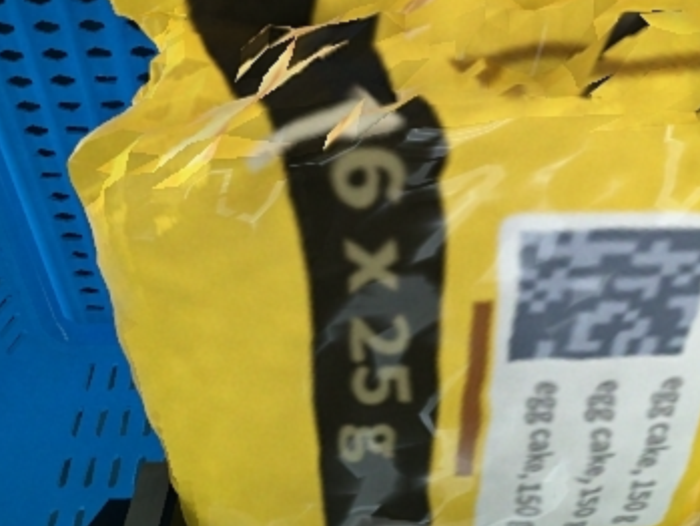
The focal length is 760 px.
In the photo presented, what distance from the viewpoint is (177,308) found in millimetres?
86

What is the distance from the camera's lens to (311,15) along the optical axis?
0.302 feet

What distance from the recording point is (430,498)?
0.103 m

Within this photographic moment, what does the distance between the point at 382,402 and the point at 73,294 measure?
0.639 feet

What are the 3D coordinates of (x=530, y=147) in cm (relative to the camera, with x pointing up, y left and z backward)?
(1.1, -1.8, -7.4)

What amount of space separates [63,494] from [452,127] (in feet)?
0.682

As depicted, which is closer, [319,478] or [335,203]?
[335,203]

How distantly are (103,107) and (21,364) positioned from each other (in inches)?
3.71

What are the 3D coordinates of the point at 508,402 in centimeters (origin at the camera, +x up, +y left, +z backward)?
(-1.7, -1.9, -9.2)

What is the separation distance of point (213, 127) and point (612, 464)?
66 millimetres

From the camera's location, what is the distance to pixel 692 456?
0.324 feet

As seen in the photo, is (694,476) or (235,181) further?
(694,476)

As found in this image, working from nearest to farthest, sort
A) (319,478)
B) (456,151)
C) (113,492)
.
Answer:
1. (456,151)
2. (319,478)
3. (113,492)

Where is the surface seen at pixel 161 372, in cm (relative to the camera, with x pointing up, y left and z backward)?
(-1.3, 2.3, -9.4)

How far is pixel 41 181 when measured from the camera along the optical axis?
0.235 metres

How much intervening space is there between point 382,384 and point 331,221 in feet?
0.076

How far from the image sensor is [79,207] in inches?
9.45

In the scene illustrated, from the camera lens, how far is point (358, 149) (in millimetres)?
74

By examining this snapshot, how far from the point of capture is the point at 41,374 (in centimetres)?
26.1

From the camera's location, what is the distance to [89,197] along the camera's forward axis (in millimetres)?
85

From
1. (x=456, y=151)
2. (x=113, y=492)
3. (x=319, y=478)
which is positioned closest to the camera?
(x=456, y=151)

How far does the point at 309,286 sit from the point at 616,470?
0.165 feet
